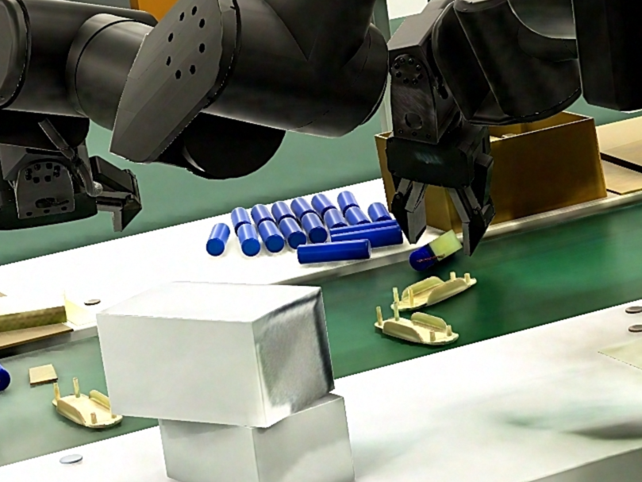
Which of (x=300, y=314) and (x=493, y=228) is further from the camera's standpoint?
(x=493, y=228)

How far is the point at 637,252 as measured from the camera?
2.24 metres

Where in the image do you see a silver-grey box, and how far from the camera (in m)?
(313, 467), 1.684 m

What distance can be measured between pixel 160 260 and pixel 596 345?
60.7 cm

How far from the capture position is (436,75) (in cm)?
211.2

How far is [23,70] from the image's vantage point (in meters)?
1.65

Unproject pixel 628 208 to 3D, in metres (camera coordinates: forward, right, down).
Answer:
(2.407, 0.300, -0.032)

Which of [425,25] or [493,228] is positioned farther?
[493,228]

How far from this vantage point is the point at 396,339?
6.791 feet

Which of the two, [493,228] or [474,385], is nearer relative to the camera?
[474,385]

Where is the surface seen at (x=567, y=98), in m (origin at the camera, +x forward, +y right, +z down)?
(2.087, 0.209, -0.121)

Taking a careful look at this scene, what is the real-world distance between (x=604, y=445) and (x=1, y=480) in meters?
0.45

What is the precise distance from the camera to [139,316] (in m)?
1.69

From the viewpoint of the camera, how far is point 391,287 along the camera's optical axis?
2.24 m

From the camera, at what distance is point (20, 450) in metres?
1.91

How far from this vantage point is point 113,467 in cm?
180.6

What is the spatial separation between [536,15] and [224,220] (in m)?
0.91

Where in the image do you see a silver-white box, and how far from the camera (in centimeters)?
(263, 352), 164.1 centimeters

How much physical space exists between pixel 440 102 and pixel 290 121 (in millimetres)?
709
